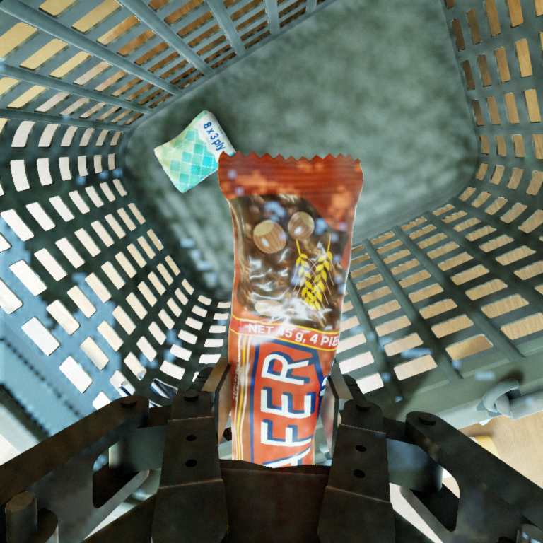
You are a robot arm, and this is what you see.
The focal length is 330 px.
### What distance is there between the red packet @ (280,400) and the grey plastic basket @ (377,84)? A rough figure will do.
About 13 inches apart.

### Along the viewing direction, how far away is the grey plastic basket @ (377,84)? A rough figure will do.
I'd say 13 inches.

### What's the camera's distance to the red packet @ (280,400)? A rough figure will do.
I'd say 5 inches.

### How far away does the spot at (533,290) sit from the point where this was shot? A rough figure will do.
That's 9 inches.

